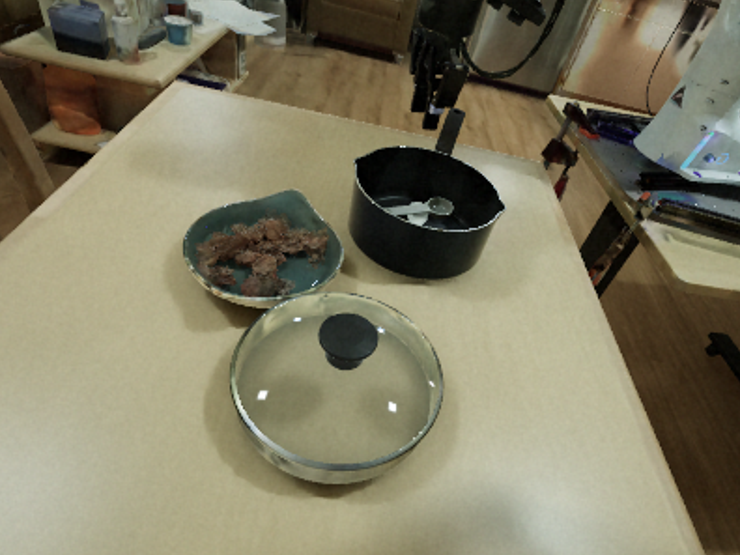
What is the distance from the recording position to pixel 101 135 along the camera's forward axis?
1.893 m

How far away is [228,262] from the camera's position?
0.567 m

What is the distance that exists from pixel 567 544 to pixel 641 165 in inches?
30.17

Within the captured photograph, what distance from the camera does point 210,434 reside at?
42.1 centimetres

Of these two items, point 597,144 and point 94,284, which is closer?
point 94,284

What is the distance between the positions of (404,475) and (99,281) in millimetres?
383

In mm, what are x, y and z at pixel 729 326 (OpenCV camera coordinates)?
(1574, 213, 1913)

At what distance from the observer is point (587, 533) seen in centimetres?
40.5

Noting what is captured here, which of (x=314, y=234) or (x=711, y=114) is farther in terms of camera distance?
(x=711, y=114)

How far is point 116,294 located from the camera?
20.40 inches

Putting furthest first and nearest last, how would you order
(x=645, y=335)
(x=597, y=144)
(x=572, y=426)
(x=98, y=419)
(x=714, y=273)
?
(x=645, y=335) → (x=597, y=144) → (x=714, y=273) → (x=572, y=426) → (x=98, y=419)

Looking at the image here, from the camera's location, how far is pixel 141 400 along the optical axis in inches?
17.11

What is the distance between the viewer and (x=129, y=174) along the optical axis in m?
0.675

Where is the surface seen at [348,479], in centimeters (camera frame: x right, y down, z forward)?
(-1.7, 17.3, 40.1)

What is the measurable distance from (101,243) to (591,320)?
62.6 centimetres

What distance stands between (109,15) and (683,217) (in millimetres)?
1971

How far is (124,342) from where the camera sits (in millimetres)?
476
